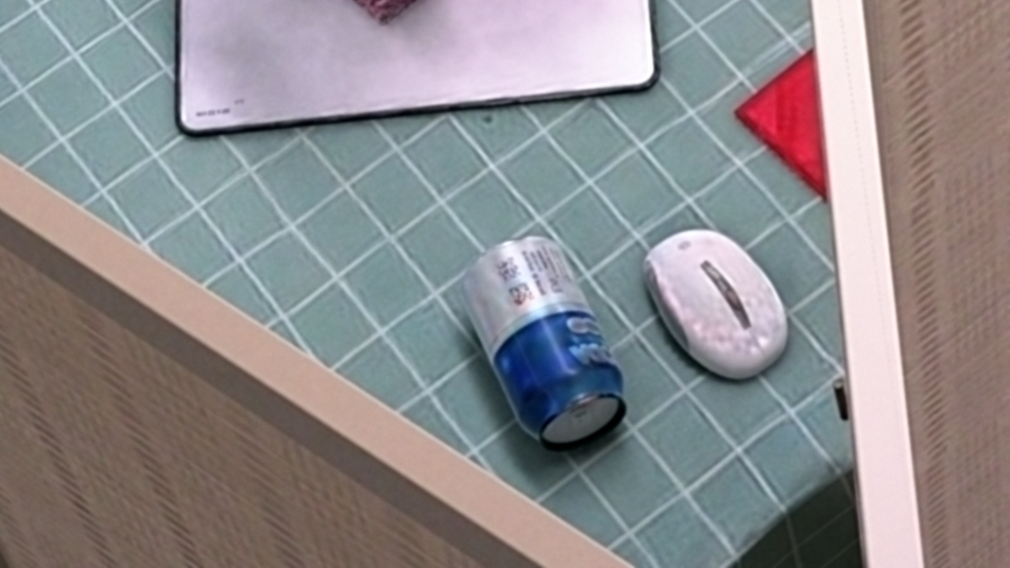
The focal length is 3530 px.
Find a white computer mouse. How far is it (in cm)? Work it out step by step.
Location: (711, 266)
Opposite edges: (673, 235), (762, 369)
Apparent size = sqrt((762 - 673)^2 + (369 - 235)^2) = 161 px
True size ≈ 9.5 cm
Depth = focal length * true size / apparent size = 3530 * 9.5 / 161 = 208.3 cm
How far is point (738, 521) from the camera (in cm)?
198.5
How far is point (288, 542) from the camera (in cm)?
114.8
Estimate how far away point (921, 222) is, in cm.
176.5
